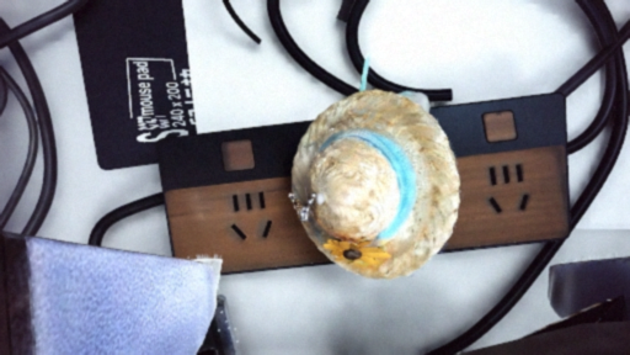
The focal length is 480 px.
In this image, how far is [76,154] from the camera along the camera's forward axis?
0.272 metres

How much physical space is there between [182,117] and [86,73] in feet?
0.201

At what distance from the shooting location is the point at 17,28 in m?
0.253

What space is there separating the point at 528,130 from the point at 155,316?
20.0cm

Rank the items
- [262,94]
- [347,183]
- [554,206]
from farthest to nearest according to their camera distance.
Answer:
1. [262,94]
2. [554,206]
3. [347,183]

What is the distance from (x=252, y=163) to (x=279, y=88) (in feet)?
0.185

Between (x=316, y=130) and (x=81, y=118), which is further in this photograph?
(x=81, y=118)

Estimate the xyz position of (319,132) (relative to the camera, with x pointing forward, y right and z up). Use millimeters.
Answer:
(201, 2, 19)

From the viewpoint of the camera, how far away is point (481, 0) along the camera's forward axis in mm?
268

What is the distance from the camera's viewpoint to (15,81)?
27.1 centimetres

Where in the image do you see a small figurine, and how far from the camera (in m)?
[369, 197], 0.166 m

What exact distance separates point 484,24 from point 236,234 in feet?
0.581

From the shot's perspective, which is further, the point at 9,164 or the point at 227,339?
the point at 9,164

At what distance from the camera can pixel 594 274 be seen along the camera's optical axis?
0.338ft

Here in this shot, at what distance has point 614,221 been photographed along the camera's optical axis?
0.852 ft

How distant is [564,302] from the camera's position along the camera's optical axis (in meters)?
0.115

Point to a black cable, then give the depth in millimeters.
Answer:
(620, 64), 254 millimeters

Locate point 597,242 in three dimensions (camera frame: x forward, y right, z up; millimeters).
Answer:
(262, 154, -35)

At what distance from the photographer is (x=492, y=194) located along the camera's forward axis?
0.753 ft
